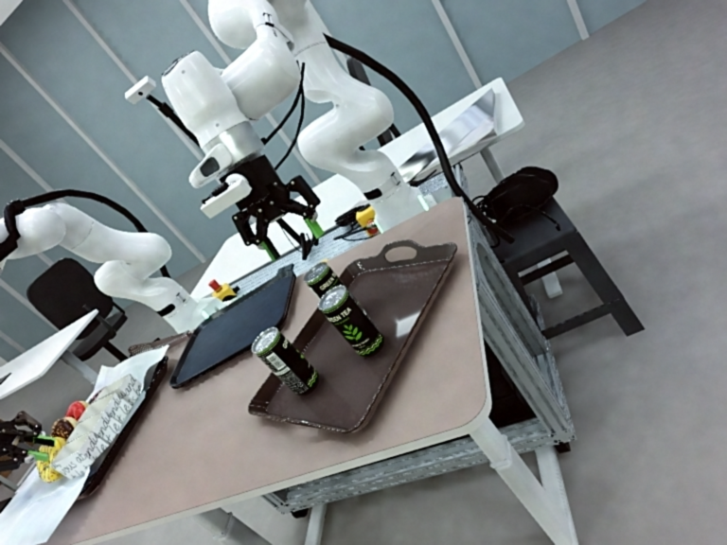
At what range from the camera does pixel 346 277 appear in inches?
40.15

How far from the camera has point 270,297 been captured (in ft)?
3.92

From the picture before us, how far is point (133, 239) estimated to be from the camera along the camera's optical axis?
1.44 meters

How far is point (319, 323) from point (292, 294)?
0.653ft

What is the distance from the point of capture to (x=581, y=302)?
1.84 m

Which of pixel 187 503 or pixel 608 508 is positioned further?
pixel 608 508

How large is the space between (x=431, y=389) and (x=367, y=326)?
5.98 inches

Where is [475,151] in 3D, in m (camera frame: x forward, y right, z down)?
(1.557, 0.363, -0.390)

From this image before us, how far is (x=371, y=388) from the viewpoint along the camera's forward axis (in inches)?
28.27

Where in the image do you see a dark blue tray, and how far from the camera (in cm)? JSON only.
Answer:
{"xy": [257, 308], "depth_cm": 118.8}

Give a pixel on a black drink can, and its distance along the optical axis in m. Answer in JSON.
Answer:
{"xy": [341, 312], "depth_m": 0.727}

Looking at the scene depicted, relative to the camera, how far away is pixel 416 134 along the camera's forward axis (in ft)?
6.81

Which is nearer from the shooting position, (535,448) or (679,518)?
(679,518)

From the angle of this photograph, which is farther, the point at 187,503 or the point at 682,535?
the point at 682,535

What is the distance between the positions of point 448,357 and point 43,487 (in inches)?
41.12

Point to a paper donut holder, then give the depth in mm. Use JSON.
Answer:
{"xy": [132, 389], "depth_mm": 1177}

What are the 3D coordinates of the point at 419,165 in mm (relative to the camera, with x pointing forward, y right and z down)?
(1685, 197, -376)

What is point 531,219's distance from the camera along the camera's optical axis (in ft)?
5.29

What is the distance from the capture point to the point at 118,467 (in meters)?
1.01

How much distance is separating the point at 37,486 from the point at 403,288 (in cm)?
98.7
